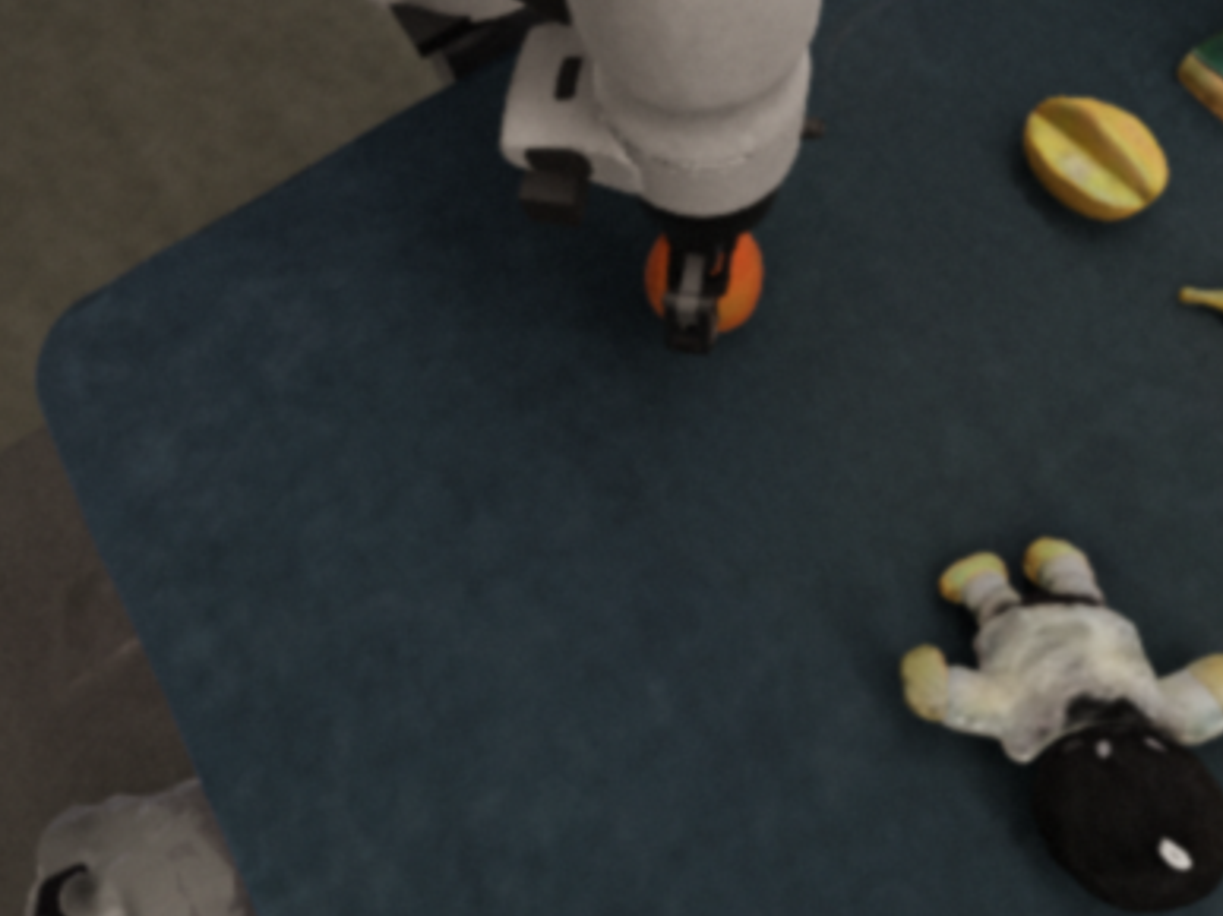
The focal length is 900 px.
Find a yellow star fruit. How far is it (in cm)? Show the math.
Location: (1110, 184)
Edges: (1042, 104), (1143, 205)
Span in pixels = sqrt((1143 - 1042)^2 + (205 - 104)^2) = 143 px
True span ≈ 9.3 cm
Depth = focal length * true span / span in pixels = 900 * 9.3 / 143 = 58.5 cm
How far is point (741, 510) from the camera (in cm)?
57.3
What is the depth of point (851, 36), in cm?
68.1
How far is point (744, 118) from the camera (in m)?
0.333
